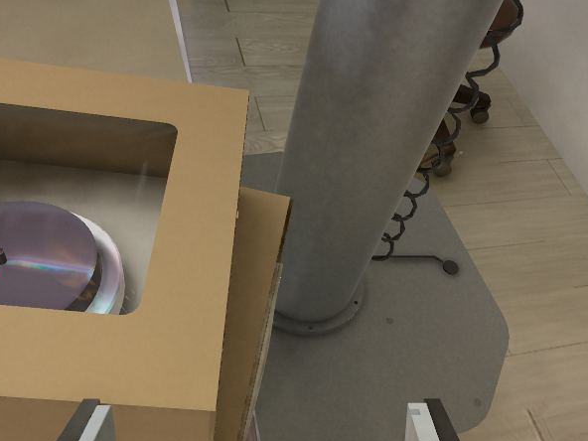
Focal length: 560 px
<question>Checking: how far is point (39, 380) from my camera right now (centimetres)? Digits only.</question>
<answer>17.0</answer>
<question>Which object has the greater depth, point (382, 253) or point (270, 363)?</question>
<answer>point (382, 253)</answer>
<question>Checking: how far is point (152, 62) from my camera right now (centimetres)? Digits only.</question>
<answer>55.2</answer>
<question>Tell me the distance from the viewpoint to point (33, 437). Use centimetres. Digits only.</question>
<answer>19.3</answer>
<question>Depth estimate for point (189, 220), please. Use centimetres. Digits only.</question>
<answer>21.6</answer>
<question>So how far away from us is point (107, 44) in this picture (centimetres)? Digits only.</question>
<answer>55.5</answer>
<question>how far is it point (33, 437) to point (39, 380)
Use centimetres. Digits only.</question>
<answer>3.7</answer>
